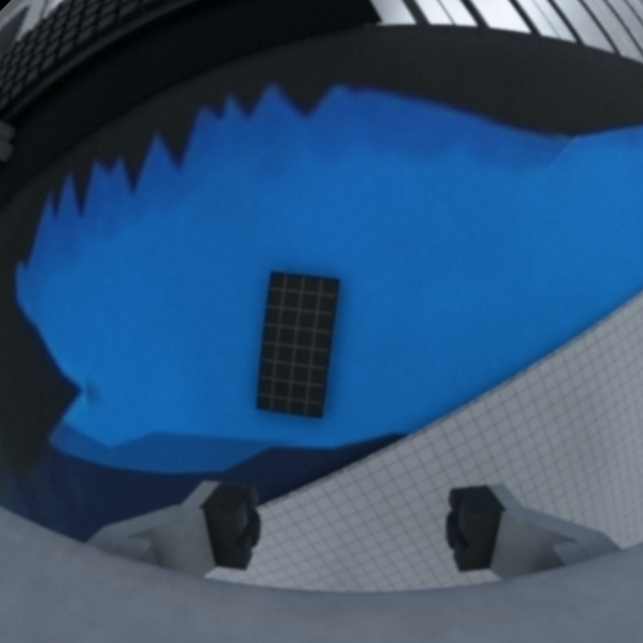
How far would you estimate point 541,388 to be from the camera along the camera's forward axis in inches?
5.60

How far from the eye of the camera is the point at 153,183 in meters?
0.165

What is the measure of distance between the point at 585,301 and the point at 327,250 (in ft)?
0.444

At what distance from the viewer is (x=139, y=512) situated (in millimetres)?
170

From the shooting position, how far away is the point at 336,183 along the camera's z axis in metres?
0.155

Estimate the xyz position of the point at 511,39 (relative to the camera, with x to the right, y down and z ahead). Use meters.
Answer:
(0.109, -0.183, 0.144)

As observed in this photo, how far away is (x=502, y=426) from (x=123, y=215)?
228 mm

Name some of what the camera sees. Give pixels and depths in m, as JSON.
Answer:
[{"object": "flat black strip", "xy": [298, 4], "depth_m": 0.154}, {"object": "black toy block", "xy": [301, 333], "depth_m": 0.152}]

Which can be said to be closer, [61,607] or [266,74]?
[61,607]

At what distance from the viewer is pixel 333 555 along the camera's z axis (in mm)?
154

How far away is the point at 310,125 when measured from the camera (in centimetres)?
15.6

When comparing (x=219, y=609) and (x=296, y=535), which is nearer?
(x=219, y=609)

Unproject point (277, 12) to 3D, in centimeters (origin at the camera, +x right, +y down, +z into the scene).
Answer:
(-3.4, -19.3, 15.6)

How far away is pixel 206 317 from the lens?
6.40 inches

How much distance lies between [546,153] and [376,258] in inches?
4.47

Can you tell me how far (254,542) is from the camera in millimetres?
78

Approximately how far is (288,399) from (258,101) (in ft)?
0.507

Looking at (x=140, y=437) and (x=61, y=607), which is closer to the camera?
(x=61, y=607)
